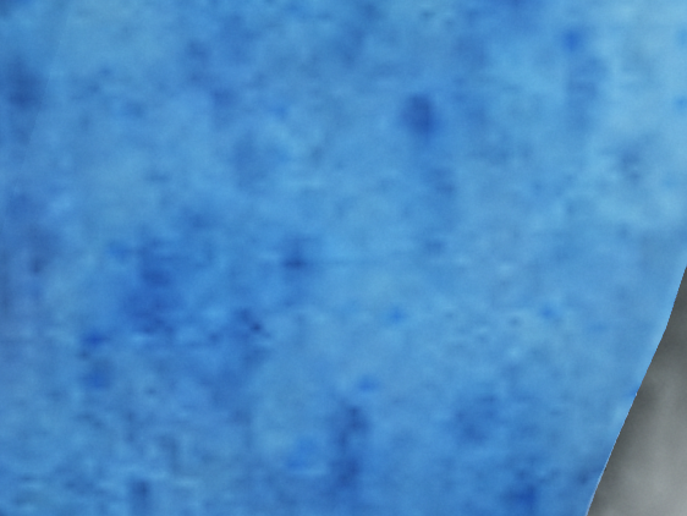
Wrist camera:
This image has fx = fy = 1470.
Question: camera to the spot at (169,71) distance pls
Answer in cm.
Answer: 13.3cm

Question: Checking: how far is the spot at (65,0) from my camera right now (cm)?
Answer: 13.1cm

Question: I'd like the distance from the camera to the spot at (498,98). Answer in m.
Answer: 0.135m

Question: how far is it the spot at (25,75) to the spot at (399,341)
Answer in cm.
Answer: 4.3cm

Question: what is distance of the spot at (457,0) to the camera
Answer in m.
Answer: 0.132m

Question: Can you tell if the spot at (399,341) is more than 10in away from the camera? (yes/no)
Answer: no

